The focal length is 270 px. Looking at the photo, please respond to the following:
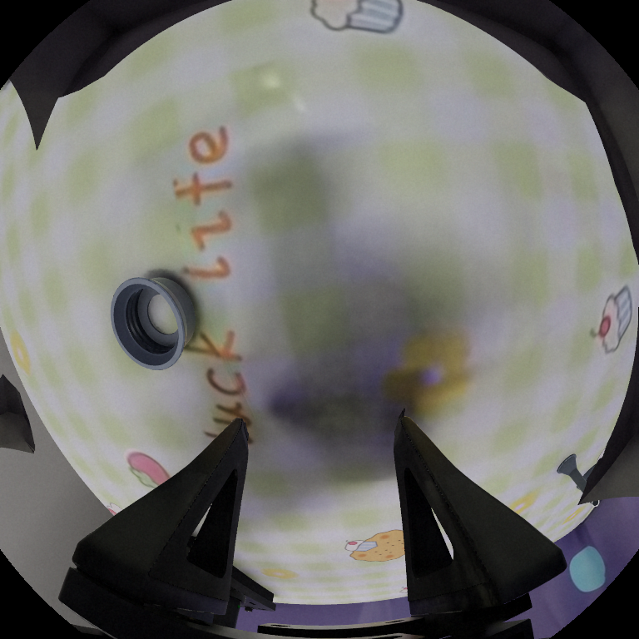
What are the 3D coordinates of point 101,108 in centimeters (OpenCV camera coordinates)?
(-10.3, -10.0, 6.9)

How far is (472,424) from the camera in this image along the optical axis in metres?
0.112

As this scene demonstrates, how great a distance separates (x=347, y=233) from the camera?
8.8 centimetres

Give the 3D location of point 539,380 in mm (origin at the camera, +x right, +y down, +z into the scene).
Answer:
(112, 31, 104)

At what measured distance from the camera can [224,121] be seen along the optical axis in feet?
0.249

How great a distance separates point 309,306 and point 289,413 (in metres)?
0.049

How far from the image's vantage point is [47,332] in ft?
0.353

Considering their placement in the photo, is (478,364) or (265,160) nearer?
(265,160)

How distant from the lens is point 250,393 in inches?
4.32

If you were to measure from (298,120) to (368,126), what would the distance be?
2.4cm

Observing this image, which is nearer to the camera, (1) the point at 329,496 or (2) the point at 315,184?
(2) the point at 315,184

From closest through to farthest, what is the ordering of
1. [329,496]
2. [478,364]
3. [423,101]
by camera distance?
[423,101], [478,364], [329,496]

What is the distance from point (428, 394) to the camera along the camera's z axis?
0.351ft

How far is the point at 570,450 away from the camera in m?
0.123

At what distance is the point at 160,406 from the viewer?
0.116 m

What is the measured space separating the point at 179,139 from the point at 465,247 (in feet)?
0.379
